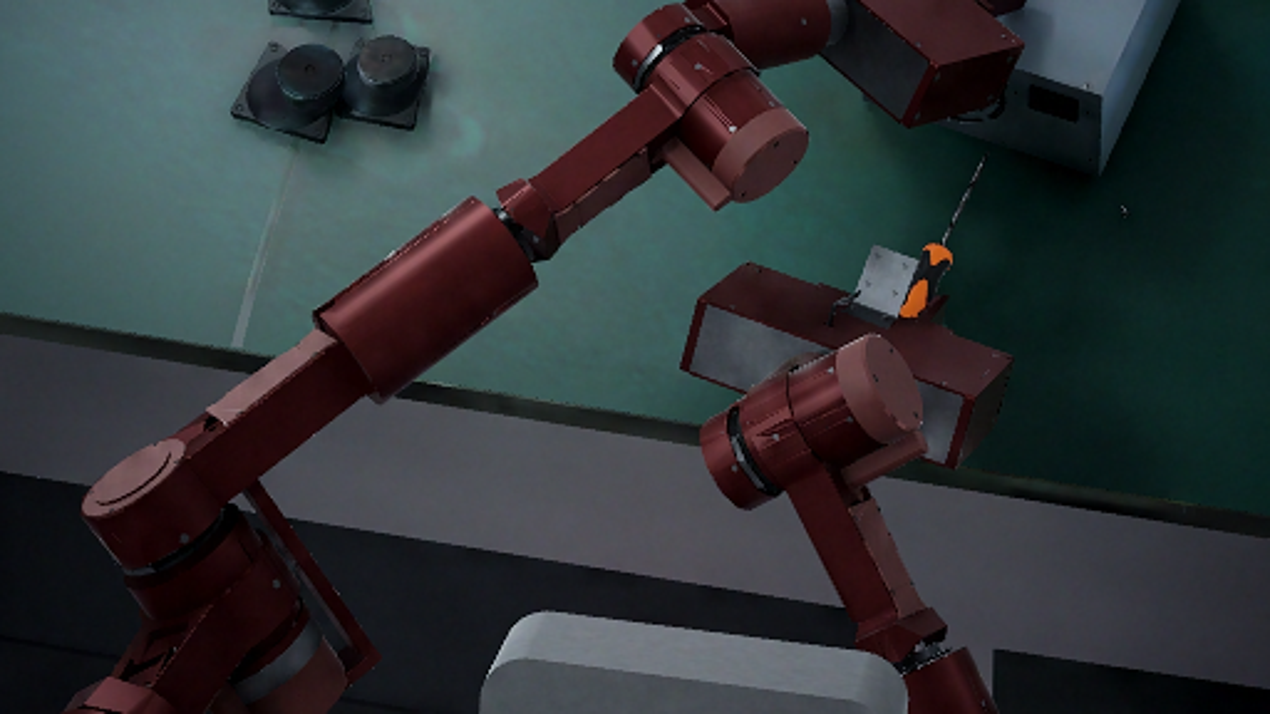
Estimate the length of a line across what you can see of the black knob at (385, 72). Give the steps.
Actual span ≈ 5.4 cm
Endpoints: (373, 123), (394, 37)
Span in pixels = √((394 − 373)² + (123 − 37)²) = 89 px
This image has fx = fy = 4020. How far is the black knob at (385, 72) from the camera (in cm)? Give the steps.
Distance from the camera = focal length × actual span / span in pixels = 4020 × 5.4 / 89 = 243.9 cm
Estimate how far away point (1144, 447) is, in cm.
229.4
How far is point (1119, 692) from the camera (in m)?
2.58
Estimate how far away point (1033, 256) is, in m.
2.37
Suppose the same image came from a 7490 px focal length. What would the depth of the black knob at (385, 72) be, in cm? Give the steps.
Distance from the camera = focal length × actual span / span in pixels = 7490 × 5.4 / 89 = 454.4 cm
